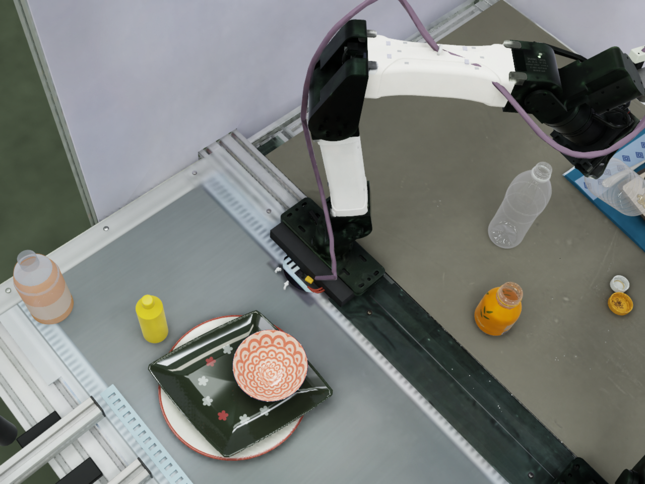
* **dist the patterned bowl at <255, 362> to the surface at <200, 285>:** 18.0 cm
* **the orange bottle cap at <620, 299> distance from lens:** 126.3 cm
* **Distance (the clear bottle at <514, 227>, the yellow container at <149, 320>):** 62.5 cm
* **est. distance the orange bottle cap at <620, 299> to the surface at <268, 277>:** 62.0 cm
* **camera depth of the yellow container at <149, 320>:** 106.3 cm
